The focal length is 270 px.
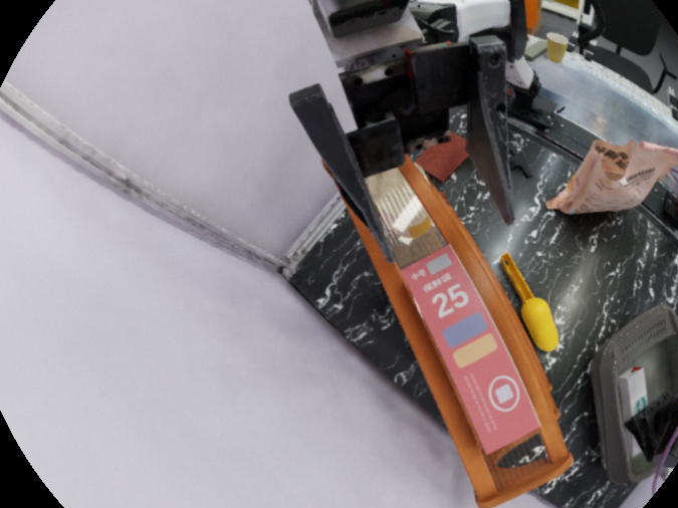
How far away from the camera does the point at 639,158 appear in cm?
21.7

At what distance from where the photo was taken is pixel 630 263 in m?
0.352

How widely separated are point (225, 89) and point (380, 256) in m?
0.411

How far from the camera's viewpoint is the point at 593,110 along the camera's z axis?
0.472 meters

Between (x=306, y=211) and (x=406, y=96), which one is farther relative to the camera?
(x=306, y=211)

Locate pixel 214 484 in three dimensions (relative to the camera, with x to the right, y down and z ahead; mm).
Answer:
(-80, 142, 110)

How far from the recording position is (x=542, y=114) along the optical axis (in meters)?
0.521

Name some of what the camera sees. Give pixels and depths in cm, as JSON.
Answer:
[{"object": "yellow scoop", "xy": [537, 308], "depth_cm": 39.9}, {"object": "yellow-tan cup", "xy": [554, 46], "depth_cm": 50.3}]

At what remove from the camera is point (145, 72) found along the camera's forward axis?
27.8 centimetres

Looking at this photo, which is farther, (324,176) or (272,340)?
(324,176)

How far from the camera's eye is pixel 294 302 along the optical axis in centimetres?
66.2

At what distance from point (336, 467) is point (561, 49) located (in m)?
1.235

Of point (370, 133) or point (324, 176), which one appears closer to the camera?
point (370, 133)

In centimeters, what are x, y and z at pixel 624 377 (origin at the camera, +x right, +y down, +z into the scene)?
(53.1, 24.1, 25.3)

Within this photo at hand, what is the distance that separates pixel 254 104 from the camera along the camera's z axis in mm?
459

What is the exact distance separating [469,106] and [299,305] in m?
0.600

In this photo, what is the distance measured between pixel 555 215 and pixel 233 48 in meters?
0.756

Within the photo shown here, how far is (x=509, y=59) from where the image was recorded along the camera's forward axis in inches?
12.29
